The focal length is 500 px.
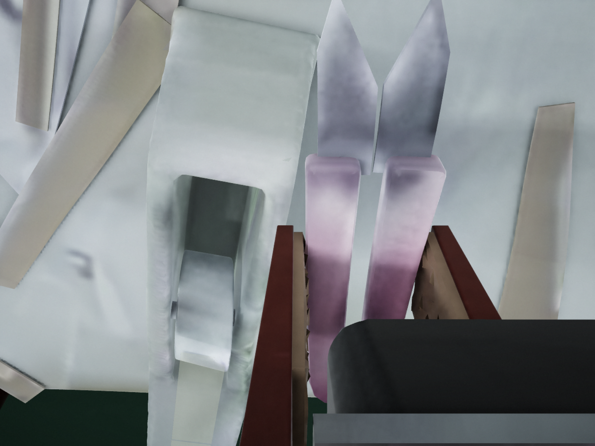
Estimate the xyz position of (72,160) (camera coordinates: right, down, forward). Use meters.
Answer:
(-0.113, -0.032, 0.254)

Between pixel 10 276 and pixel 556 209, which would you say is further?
pixel 10 276

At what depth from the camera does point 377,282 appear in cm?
10.8

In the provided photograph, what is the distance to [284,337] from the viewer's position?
0.081 meters

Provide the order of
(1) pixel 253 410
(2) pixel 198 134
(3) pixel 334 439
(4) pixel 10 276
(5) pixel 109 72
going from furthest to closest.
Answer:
(4) pixel 10 276 → (5) pixel 109 72 → (2) pixel 198 134 → (1) pixel 253 410 → (3) pixel 334 439

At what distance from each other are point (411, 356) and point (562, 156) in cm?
26.1

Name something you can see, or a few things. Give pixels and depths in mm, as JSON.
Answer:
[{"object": "narrow tan strip", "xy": [42, 52], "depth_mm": 223}]

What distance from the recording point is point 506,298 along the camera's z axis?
0.306m

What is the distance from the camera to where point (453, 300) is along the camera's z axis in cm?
8.9

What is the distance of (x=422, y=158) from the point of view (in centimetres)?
9.6

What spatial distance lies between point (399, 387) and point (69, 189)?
0.271 m

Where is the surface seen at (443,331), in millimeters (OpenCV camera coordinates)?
(10, 7, 33)

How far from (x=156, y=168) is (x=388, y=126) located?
0.256ft

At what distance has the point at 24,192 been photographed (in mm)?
263

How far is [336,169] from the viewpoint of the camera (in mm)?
93

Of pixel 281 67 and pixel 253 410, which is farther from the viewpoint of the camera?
pixel 281 67

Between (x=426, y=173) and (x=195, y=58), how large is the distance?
10.6 cm

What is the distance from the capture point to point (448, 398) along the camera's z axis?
0.024 metres
